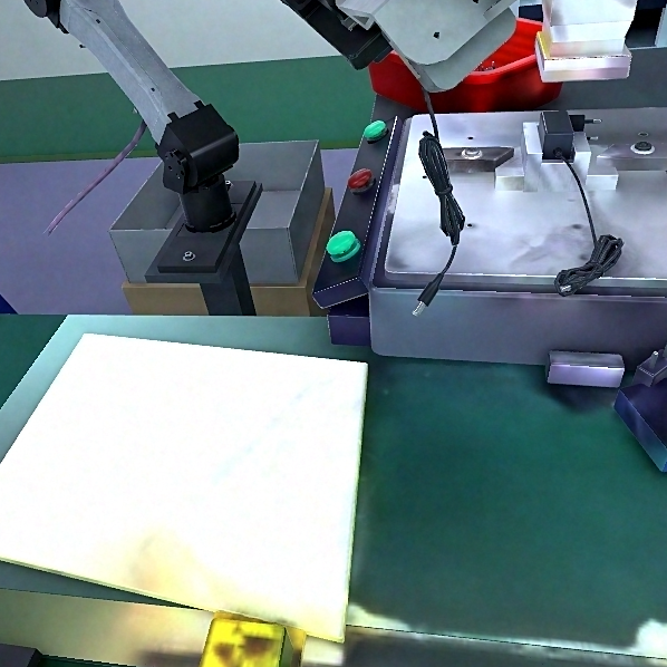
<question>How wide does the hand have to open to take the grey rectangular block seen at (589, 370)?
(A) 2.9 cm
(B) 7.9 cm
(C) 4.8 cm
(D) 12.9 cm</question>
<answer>(A) 2.9 cm</answer>
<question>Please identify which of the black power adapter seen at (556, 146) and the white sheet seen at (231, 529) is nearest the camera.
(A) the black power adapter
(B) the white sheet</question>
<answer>(B) the white sheet</answer>
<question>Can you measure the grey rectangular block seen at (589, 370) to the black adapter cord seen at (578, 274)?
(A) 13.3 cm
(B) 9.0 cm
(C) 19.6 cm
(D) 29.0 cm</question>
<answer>(B) 9.0 cm</answer>
